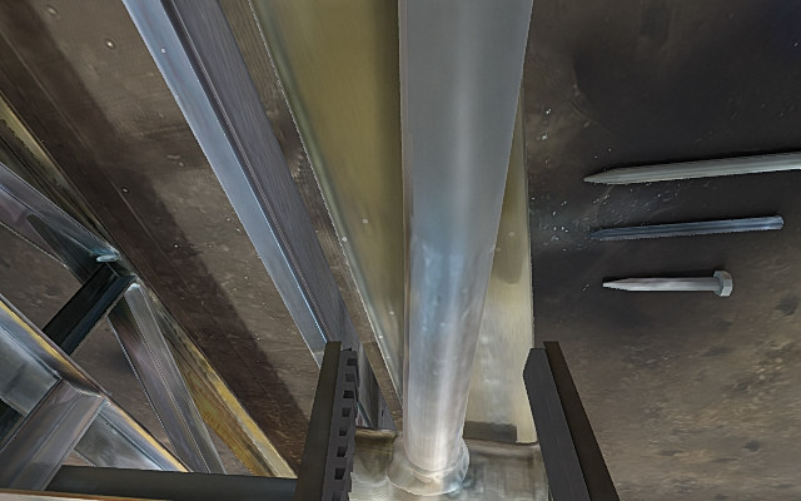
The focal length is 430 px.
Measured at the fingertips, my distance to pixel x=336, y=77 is 69 mm.
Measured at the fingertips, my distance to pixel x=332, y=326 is 175 mm.
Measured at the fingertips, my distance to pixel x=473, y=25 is 73 mm.
